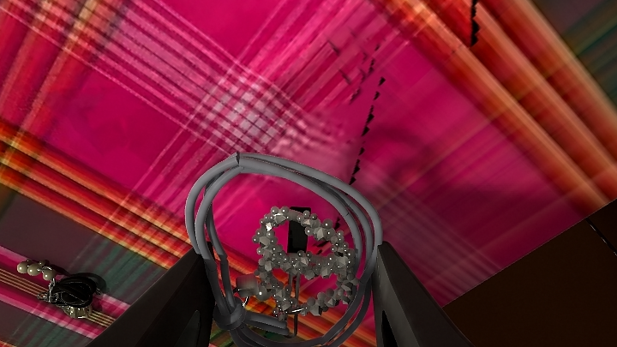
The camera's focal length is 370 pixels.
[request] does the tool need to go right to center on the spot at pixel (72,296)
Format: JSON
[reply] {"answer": false}
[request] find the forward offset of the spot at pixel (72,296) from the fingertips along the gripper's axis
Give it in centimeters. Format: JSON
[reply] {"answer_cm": 4.7}
